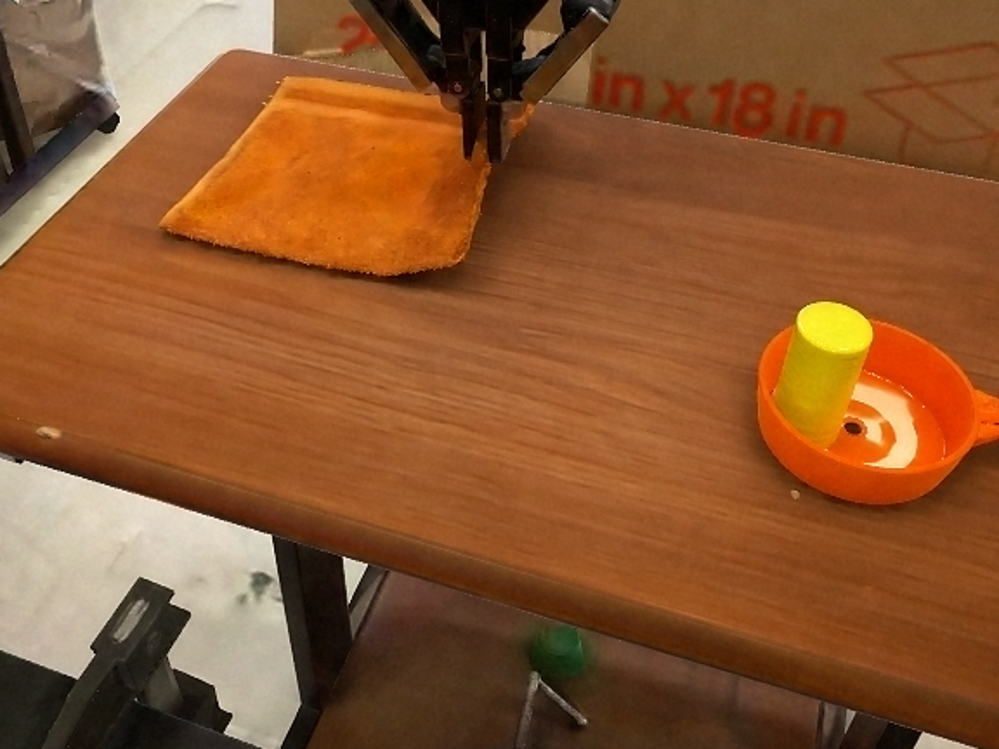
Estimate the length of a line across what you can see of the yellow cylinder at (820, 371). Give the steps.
Physical size ≈ 2.9 cm
Edges: (784, 359), (855, 384)
Size in pixels = √((855 − 784)² + (384 − 359)²) = 75 px
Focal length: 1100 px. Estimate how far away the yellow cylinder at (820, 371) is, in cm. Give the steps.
Depth = focal length × physical size / size in pixels = 1100 × 2.9 / 75 = 42.5 cm
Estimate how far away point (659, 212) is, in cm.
60.7
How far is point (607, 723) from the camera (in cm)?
110.9
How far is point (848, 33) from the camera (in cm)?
64.7
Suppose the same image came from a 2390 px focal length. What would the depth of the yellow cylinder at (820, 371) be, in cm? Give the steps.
Depth = focal length × physical size / size in pixels = 2390 × 2.9 / 75 = 92.4 cm
